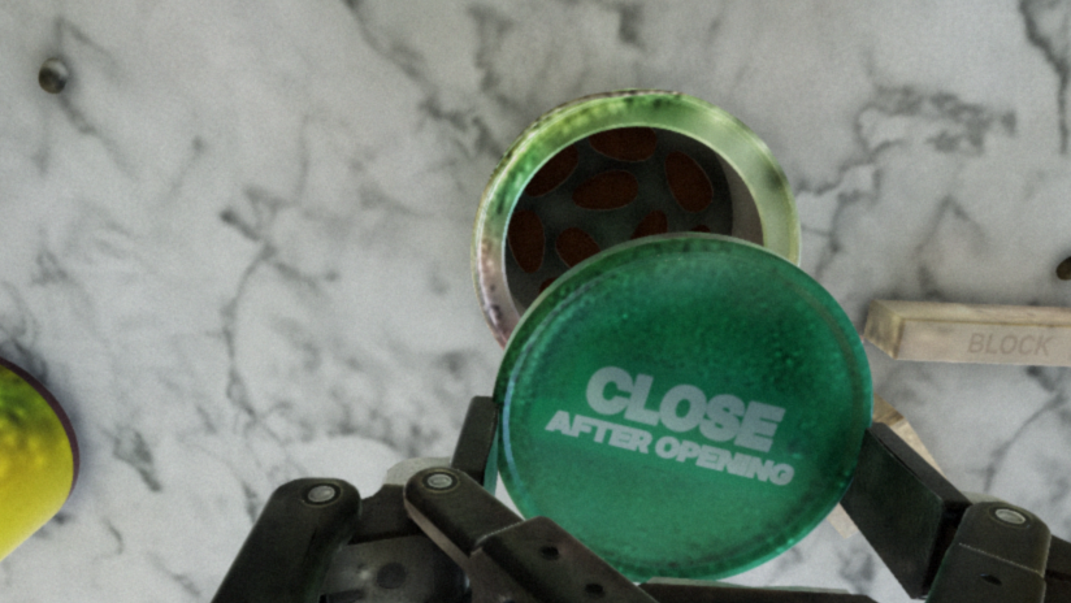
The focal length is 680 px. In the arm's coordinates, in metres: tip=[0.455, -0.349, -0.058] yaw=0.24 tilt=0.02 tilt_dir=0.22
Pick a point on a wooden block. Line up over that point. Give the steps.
Wooden block: at (1067, 342)
Where the gripper would land: (649, 383)
Error right in the picture ≈ 0.144 m
Error up in the picture ≈ 0.011 m
Picture right, in the arm's axes = (cos(yaw), sin(yaw)) = (cos(0.24), sin(0.24)) = (0.971, 0.238)
Picture up, in the arm's axes = (-sin(yaw), cos(yaw)) = (-0.238, 0.971)
Move = error right × picture right + error up × picture up = 0.144 × (0.971, 0.238) + 0.011 × (-0.238, 0.971) = (0.137, 0.045) m
Goal = tip + move = (0.455, -0.349) + (0.137, 0.045) = (0.592, -0.304) m
Distance to move = √(0.137² + 0.045²) = 0.144 m
Lined up before the move (within 0.02 m)? 0.144 ≥ 0.02, so no
